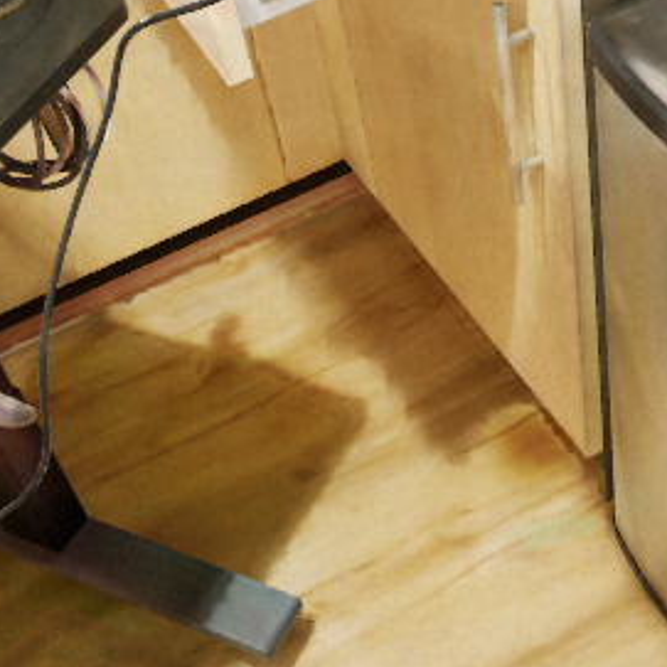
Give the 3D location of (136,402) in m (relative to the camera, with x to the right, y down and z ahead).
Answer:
(-0.240, 0.084, 1.654)

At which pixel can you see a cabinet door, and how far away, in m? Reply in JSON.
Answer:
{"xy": [518, 215], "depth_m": 1.230}

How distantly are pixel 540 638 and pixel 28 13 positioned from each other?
794 millimetres

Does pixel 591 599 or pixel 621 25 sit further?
pixel 591 599

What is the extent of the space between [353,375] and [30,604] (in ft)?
1.482

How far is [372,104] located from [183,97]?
0.746ft

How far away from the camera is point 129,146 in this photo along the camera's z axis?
1.578 m

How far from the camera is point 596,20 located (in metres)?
0.952

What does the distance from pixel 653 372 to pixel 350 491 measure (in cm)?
50.3

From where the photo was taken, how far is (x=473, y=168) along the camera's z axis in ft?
4.218

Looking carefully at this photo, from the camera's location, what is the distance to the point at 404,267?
172.8cm

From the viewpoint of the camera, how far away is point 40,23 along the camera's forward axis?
0.898 metres

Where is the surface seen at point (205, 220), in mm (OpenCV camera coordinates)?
(-161, -142, 1699)

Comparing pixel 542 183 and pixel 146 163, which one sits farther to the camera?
pixel 146 163

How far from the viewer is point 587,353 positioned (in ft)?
4.083

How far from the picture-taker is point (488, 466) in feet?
4.914

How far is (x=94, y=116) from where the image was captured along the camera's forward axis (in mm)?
1532
